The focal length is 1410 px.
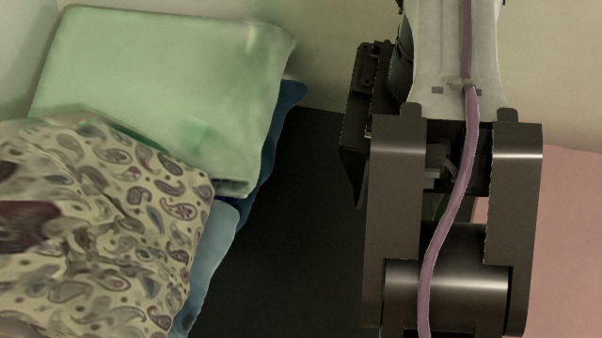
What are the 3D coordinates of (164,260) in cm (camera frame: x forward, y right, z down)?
(112.1, -10.9, 7.3)

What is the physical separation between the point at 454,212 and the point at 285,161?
23.20 inches

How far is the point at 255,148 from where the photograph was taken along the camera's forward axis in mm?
1223

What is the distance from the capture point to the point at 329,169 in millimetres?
1316

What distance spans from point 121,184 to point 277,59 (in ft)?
0.81

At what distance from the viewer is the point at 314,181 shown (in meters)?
1.31

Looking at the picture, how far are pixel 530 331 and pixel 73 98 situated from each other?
452 mm

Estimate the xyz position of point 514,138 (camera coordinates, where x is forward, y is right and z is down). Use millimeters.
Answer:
(740, 112, -16)

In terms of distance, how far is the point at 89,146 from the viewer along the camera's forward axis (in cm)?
116.8

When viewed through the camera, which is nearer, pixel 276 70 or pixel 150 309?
pixel 150 309

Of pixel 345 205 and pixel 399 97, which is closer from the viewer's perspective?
pixel 399 97

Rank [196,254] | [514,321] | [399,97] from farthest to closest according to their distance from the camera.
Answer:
[196,254]
[399,97]
[514,321]

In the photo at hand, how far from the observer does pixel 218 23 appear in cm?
133.8

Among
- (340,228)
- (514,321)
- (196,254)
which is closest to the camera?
(514,321)

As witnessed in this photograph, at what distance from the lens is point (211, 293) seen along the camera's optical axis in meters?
1.23

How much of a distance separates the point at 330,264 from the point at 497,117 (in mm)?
511

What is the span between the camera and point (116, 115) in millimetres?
1251

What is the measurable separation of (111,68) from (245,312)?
0.868ft

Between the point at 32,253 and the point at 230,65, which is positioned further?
the point at 230,65

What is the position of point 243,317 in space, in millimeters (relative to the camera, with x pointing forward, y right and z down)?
(1211, -50, 128)

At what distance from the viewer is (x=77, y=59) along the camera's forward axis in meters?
1.30

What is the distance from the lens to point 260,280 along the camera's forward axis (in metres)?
1.24

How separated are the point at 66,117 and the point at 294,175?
0.760 feet
